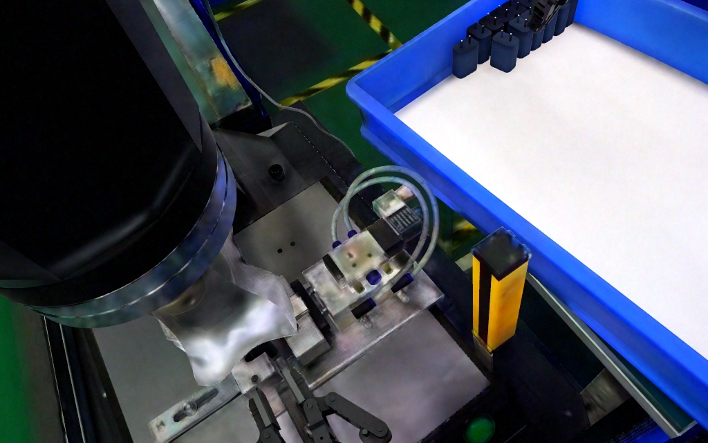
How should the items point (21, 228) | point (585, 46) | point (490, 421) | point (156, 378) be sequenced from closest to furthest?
1. point (21, 228)
2. point (490, 421)
3. point (156, 378)
4. point (585, 46)

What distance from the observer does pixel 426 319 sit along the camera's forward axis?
57.4cm

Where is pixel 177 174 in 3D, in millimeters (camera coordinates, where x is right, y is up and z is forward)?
(-87, 23, 243)

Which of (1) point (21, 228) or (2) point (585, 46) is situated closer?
(1) point (21, 228)

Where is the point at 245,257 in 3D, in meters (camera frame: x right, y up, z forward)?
(-0.144, -0.048, 0.651)

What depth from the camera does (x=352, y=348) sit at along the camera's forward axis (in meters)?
0.557

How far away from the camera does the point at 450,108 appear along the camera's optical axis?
2.382 ft

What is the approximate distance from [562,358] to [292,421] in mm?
1002

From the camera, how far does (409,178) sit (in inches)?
65.37

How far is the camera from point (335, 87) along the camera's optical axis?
1.936 meters

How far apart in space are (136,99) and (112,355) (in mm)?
497

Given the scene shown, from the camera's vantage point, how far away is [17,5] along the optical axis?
0.502 feet

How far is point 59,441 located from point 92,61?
1.852 ft

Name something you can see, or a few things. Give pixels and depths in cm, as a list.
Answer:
- large blue bin (616, 328): 50.0 cm
- yellow light curtain (499, 296): 38.7 cm
- air hose (403, 272): 52.5 cm

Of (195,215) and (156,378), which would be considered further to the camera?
(156,378)

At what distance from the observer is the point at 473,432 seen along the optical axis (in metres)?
0.535

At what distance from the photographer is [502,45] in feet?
2.351

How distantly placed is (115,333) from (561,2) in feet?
2.245
